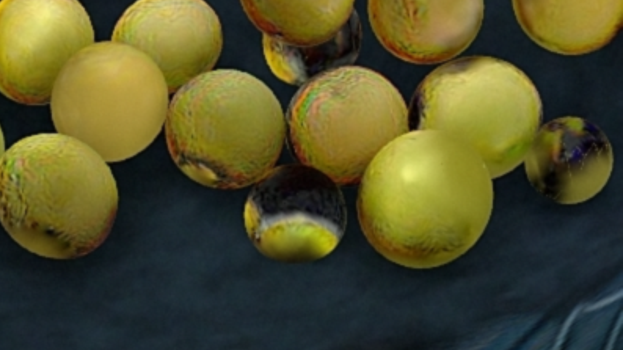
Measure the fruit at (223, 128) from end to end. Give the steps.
Real size ≈ 3.3 cm
Endpoints: (164, 128), (285, 128)
Size in pixels = 285 - 164 = 121 px
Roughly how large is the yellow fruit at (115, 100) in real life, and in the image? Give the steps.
Real size ≈ 3.2 cm
Endpoints: (61, 67), (161, 129)
Size in pixels = sqrt((161 - 61)^2 + (129 - 67)^2) = 118 px
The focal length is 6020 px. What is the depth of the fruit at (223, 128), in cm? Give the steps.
Distance from the camera = focal length * real size / size in pixels = 6020 * 3.3 / 121 = 164.2 cm
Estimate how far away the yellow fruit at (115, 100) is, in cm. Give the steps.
Distance from the camera = focal length * real size / size in pixels = 6020 * 3.2 / 118 = 163.3 cm
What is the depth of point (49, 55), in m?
1.675
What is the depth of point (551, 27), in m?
1.667
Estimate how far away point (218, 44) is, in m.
1.683
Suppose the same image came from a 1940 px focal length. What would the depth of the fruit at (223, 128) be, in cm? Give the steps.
Distance from the camera = focal length * real size / size in pixels = 1940 * 3.3 / 121 = 52.9 cm
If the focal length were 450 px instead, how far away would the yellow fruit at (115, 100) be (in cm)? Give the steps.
Distance from the camera = focal length * real size / size in pixels = 450 * 3.2 / 118 = 12.2 cm
